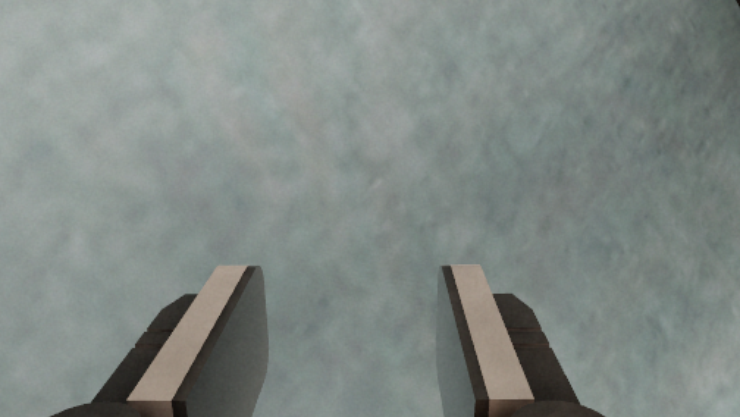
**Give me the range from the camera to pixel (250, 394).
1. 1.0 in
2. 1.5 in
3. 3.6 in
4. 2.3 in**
3

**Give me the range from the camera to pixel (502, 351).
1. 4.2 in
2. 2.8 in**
2

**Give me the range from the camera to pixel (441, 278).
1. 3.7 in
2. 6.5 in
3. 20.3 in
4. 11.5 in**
1

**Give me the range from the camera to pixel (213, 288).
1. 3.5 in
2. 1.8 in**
1

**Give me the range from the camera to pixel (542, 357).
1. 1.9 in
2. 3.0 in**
2

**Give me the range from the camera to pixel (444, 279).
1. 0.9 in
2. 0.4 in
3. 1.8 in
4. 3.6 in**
4

